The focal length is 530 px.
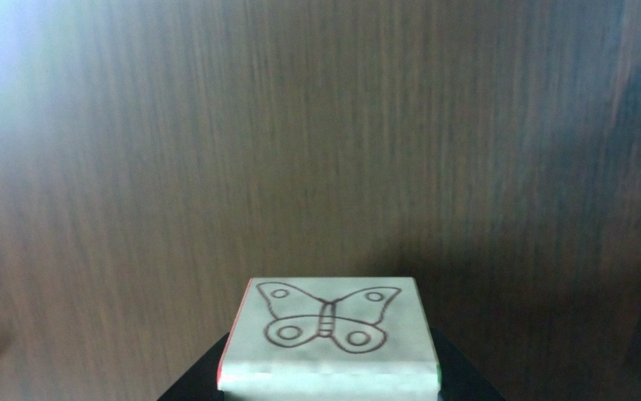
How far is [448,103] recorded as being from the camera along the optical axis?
0.124 meters

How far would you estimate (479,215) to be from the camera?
0.433 feet

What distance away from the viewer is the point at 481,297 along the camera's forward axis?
5.48 inches

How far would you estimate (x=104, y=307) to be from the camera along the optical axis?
0.145m

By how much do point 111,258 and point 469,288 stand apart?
9.5 cm

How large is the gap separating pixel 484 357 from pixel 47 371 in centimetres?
12.5

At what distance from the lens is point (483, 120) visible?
0.408 ft

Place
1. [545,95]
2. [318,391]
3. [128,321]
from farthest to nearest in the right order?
[128,321], [545,95], [318,391]

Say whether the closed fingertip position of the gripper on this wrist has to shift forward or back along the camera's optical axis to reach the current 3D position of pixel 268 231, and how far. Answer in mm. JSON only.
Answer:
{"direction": "forward", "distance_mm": 38}

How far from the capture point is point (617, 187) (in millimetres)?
128

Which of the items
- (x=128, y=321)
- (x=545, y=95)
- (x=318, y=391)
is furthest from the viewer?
(x=128, y=321)

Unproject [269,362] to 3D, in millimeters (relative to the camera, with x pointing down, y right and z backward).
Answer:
(22, -7, -72)

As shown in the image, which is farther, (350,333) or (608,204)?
(608,204)

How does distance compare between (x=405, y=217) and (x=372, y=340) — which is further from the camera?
(x=405, y=217)

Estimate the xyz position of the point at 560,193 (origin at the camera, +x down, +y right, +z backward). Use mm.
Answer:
(-2, 59, -129)

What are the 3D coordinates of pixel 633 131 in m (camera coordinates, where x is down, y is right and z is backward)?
(-0.016, 0.074, -0.124)

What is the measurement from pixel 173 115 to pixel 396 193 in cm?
5.8

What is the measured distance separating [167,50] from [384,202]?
0.063 meters

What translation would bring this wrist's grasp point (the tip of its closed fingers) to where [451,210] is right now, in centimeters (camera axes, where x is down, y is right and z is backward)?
(-2.6, 3.1, -3.4)

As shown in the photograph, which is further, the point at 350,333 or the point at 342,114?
the point at 342,114

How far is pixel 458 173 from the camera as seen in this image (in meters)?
0.129

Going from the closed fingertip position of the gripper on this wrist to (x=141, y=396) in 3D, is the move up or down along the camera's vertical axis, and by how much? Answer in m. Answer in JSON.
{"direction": "down", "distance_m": 0.029}

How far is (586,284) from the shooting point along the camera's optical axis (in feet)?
0.449

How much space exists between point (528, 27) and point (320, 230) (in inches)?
2.67

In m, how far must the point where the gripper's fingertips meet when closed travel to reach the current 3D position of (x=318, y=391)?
0.028

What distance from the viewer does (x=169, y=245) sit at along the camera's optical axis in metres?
0.138

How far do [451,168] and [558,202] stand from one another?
0.092 ft
